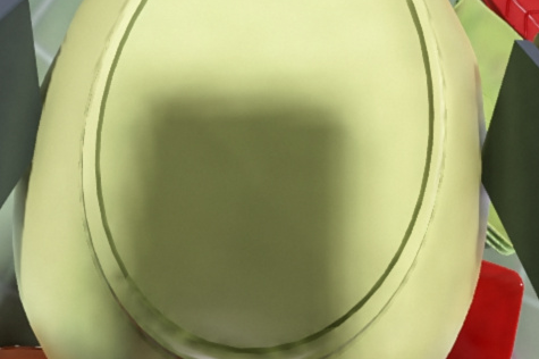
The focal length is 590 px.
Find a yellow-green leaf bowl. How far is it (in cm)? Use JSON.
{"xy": [261, 336], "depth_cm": 6.3}
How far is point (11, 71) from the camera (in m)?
0.070
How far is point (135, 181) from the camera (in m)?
0.067
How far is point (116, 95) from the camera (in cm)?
7.0
